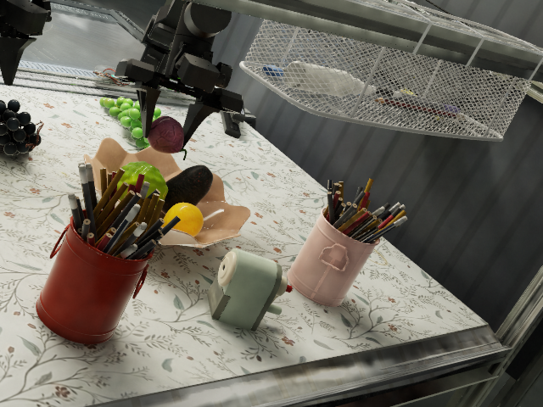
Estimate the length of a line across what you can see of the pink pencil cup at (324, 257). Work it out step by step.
Physical size ≈ 8.9 cm
Edge pixels: (303, 245), (357, 276)
Size in the image = √((357 - 303)² + (276 - 245)²) = 62 px
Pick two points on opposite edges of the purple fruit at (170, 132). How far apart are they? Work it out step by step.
Physical size ≈ 5.2 cm
Edge pixels: (164, 153), (175, 119)
Size in the image = √((175 - 164)² + (153 - 119)²) = 36 px
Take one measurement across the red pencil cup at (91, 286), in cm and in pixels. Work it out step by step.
Physical size ≈ 9.0 cm
Edge pixels: (50, 269), (128, 301)
Size in the image = √((128 - 50)² + (301 - 269)²) = 84 px
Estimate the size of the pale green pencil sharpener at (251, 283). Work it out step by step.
Physical size ≈ 9.6 cm
Edge pixels: (237, 327), (261, 256)
Size in the image = √((261 - 237)² + (327 - 256)²) = 75 px
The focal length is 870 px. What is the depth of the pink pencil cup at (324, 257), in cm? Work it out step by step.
Depth = focal length · physical size / size in the image = 870 · 8.9 / 62 = 124.9 cm
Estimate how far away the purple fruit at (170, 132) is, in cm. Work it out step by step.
Depth = focal length · physical size / size in the image = 870 · 5.2 / 36 = 125.7 cm
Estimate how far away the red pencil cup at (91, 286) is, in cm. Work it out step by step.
Depth = focal length · physical size / size in the image = 870 · 9.0 / 84 = 93.2 cm
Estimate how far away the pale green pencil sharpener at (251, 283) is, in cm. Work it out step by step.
Depth = focal length · physical size / size in the image = 870 · 9.6 / 75 = 111.4 cm
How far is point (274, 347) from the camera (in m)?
1.105
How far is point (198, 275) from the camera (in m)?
1.181
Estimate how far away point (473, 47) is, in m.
0.841
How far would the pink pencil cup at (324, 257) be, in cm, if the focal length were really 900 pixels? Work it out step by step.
Depth = focal length · physical size / size in the image = 900 · 8.9 / 62 = 129.2 cm
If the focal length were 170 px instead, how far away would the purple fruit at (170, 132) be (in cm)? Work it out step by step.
Depth = focal length · physical size / size in the image = 170 · 5.2 / 36 = 24.6 cm
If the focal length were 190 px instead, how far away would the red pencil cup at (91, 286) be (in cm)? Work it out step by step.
Depth = focal length · physical size / size in the image = 190 · 9.0 / 84 = 20.4 cm
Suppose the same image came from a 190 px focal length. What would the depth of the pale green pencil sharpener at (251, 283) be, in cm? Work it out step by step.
Depth = focal length · physical size / size in the image = 190 · 9.6 / 75 = 24.3 cm
